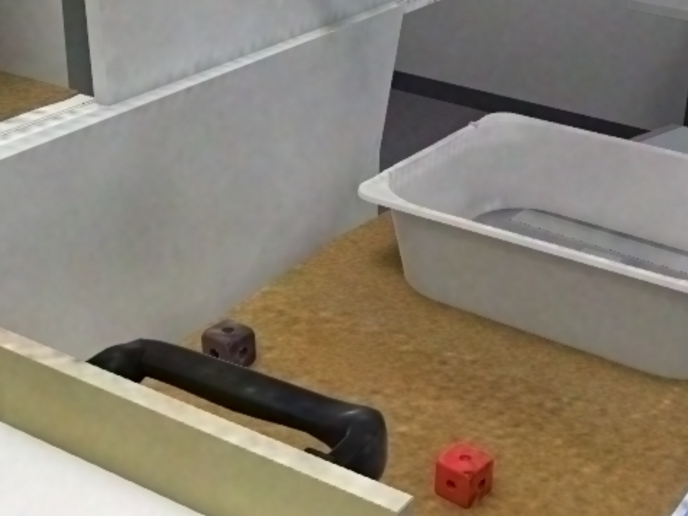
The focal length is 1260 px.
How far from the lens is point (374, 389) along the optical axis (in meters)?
1.10

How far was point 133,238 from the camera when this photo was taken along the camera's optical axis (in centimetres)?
107.4

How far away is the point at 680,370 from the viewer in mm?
1111

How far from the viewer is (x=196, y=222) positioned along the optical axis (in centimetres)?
114.0

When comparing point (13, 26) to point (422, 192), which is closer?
point (13, 26)

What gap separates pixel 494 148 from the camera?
141.5 centimetres

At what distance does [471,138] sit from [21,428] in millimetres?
712

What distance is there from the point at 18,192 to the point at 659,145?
142.6 centimetres

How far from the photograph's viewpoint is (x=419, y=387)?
1.11 metres

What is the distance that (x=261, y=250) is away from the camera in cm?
124.4

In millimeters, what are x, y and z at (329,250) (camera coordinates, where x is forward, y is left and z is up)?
(1345, 15, 8)

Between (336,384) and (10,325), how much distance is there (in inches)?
11.29

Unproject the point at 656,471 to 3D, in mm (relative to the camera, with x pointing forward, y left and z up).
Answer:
(998, -251, -171)

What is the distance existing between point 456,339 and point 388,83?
330mm

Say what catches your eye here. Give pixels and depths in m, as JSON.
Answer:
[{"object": "white plastic bin", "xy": [620, 219], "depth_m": 1.379}, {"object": "red block", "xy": [456, 479], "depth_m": 0.946}]

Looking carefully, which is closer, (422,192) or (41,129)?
(41,129)

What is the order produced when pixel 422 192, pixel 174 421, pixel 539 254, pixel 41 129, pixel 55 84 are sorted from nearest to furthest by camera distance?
pixel 174 421 < pixel 41 129 < pixel 55 84 < pixel 539 254 < pixel 422 192

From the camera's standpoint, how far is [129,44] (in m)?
1.03
